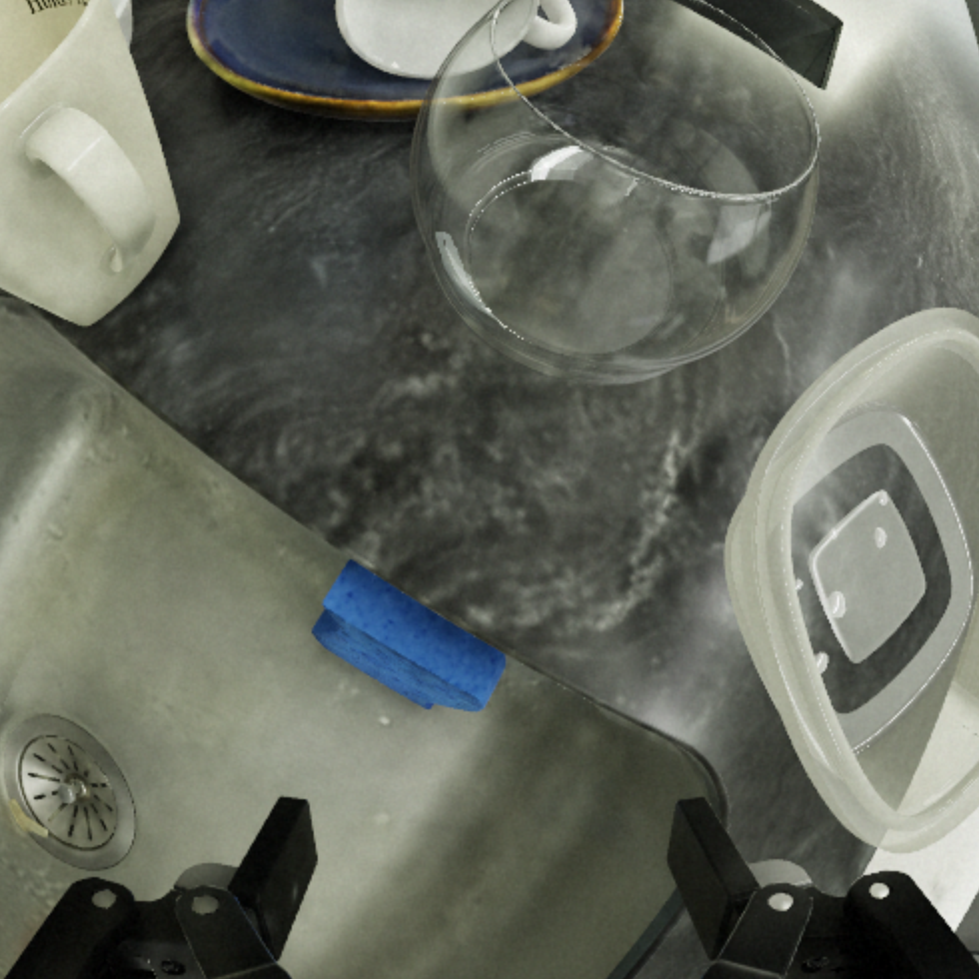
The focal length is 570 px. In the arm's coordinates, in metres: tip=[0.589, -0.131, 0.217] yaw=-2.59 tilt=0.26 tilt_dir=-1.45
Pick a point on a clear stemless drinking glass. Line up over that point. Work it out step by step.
Clear stemless drinking glass: at (644, 148)
Spot straight below the gripper: (453, 688)
Offset right in the picture ≈ 0.066 m
Offset up in the picture ≈ 0.226 m
Picture right, in the arm's axes = (cos(yaw), sin(yaw)) = (cos(-2.59), sin(-2.59)) = (-0.852, -0.524)
Picture up, in the arm's axes = (-sin(yaw), cos(yaw)) = (0.524, -0.852)
Move = offset right × picture right + offset up × picture up = 0.066 × (-0.852, -0.524) + 0.226 × (0.524, -0.852) = (0.062, -0.227) m
Goal = tip + move = (0.589, -0.131) + (0.062, -0.227) = (0.651, -0.358) m
Distance to move = √(0.062² + (-0.227)²) = 0.235 m
Lined up before moving (within 0.02 m)? 0.235 ≥ 0.02, so no
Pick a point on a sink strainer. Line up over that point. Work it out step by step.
Sink strainer: at (68, 800)
Spot straight below the gripper: (453, 688)
Offset right in the picture ≈ -0.259 m
Offset up in the picture ≈ -0.108 m
Picture right, in the arm's axes = (cos(yaw), sin(yaw)) = (cos(-2.59), sin(-2.59)) = (-0.852, -0.524)
Picture up, in the arm's axes = (-sin(yaw), cos(yaw)) = (0.524, -0.852)
Move = offset right × picture right + offset up × picture up = -0.259 × (-0.852, -0.524) + (-0.108) × (0.524, -0.852) = (0.164, 0.228) m
Goal = tip + move = (0.589, -0.131) + (0.164, 0.228) = (0.753, 0.097) m
Distance to move = √(0.164² + 0.228²) = 0.281 m
Lined up before moving (within 0.02 m)? 0.281 ≥ 0.02, so no
